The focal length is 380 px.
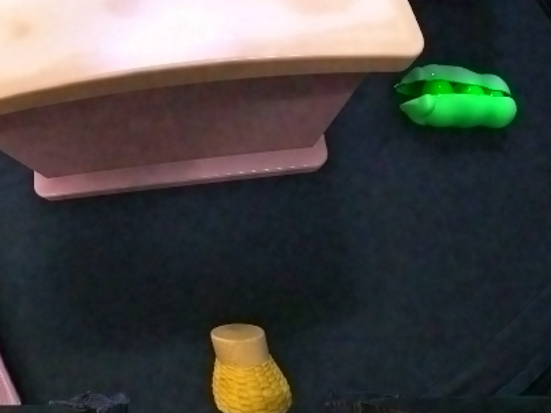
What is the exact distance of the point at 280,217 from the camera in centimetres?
18.6

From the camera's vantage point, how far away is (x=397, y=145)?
0.204 metres

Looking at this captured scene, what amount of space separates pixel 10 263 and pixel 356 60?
0.185 m

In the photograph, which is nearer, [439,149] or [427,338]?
[427,338]

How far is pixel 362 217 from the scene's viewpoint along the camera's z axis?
19.3 cm

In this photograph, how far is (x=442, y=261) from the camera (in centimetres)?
19.6

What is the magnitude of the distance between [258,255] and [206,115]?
3.17 inches

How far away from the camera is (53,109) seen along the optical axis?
9.7 centimetres

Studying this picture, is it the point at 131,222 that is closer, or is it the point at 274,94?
the point at 274,94

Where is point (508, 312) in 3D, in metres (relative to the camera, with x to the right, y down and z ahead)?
(0.144, 0.065, 0.198)

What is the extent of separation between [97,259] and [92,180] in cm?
3.9

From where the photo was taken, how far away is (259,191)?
0.187 metres

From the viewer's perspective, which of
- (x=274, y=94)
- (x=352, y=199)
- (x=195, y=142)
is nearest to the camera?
(x=274, y=94)

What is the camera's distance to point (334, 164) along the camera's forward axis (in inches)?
7.71

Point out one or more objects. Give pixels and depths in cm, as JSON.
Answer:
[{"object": "box", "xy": [214, 64], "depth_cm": 7.8}]

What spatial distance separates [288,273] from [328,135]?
0.245ft

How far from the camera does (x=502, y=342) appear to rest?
0.195 metres

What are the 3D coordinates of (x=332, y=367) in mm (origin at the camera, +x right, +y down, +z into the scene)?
(30, 80, 177)
